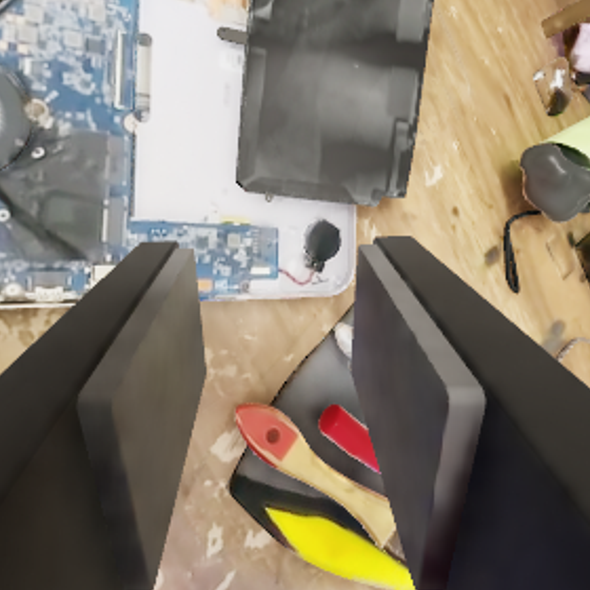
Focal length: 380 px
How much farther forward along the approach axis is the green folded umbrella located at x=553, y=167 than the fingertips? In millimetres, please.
About 172 millimetres
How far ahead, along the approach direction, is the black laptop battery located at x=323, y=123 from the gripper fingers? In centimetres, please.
About 15.1 centimetres
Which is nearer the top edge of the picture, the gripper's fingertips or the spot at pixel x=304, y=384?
The gripper's fingertips
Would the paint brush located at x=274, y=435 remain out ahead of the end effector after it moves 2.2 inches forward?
Yes
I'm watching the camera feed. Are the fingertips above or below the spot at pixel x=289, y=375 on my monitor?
Above
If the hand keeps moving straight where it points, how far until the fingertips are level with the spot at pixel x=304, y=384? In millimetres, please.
About 112 millimetres
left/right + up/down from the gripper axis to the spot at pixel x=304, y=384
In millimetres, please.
Right by 18 millimetres; down by 113 millimetres
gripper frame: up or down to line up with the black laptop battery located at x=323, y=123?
Up
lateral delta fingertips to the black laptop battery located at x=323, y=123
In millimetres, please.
Right by 27 millimetres
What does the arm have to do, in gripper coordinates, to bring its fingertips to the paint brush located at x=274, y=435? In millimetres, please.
Right by 1 millimetre; down by 124 millimetres; forward by 88 millimetres
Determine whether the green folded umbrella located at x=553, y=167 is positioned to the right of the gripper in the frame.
Yes
